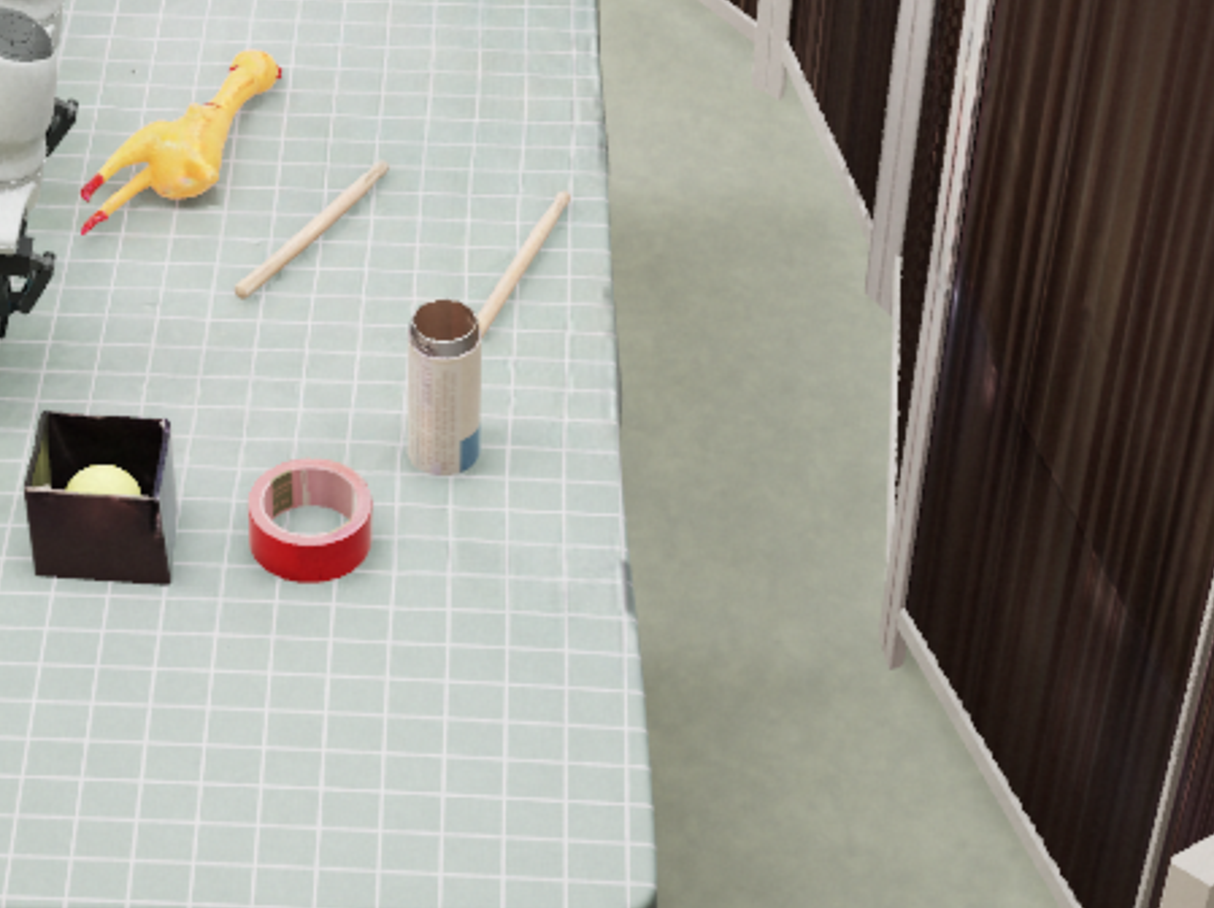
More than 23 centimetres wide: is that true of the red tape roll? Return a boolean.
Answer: False
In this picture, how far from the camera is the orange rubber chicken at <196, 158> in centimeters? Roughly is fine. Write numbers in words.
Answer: Three hundred two centimetres.
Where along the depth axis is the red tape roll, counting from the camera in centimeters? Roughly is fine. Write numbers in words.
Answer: Two hundred seventy-three centimetres.
